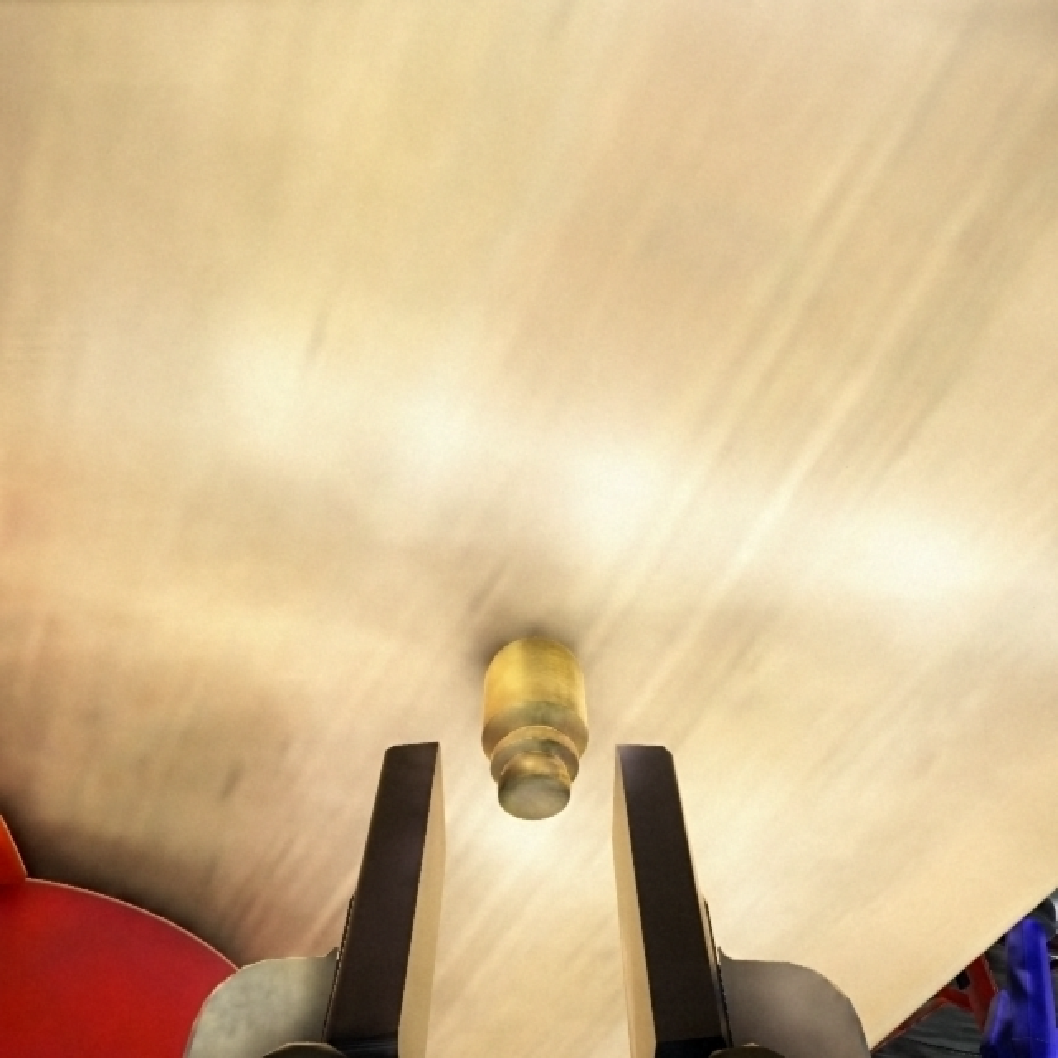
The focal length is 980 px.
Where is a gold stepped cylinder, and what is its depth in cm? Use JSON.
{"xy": [538, 741], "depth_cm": 12.1}
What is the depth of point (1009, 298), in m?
0.113
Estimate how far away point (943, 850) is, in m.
0.164
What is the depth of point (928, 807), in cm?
15.8
